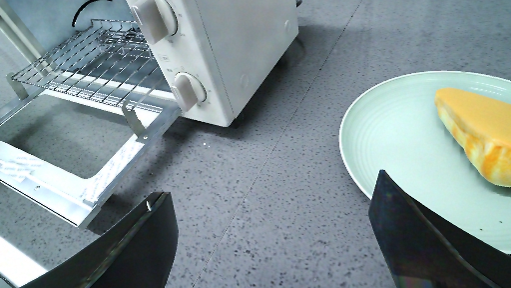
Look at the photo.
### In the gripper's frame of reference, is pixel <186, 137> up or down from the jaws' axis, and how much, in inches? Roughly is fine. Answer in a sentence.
The up/down offset of pixel <186, 137> from the tool axis, in the gripper's frame, is 3 inches down.

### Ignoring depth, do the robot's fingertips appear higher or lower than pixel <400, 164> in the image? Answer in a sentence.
The robot's fingertips are lower in the image.

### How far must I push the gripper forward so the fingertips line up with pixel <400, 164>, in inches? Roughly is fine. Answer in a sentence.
The approach-axis offset between the TCP and pixel <400, 164> is 5 inches.

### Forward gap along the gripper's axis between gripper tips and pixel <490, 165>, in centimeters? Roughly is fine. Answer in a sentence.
The axial distance from the jaws to pixel <490, 165> is 9 centimeters.

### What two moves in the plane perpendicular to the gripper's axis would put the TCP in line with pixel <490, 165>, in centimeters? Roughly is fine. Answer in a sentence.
The in-plane displacement from the gripper axis to pixel <490, 165> amounts to 17 centimeters right and 4 centimeters down.

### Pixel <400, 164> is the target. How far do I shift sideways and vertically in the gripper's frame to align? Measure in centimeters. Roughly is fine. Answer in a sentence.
In the gripper frame, pointing the fingers straight at pixel <400, 164> calls for a shift of 13 centimeters right and 7 centimeters down.

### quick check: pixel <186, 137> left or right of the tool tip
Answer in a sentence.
To grasp pixel <186, 137>, the jaws have to slide left.

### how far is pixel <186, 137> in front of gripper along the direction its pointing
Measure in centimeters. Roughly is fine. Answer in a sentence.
Along the tool axis, pixel <186, 137> sits beyond the tool tip by 23 centimeters.

